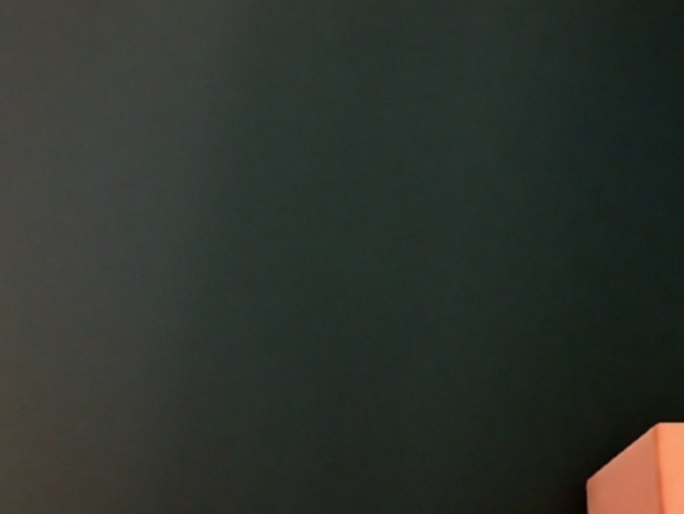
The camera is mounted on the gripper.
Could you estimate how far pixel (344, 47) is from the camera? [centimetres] 16.1
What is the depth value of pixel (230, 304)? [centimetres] 15.0
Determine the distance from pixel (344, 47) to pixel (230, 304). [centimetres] 3.7
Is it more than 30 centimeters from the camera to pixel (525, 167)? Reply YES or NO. NO
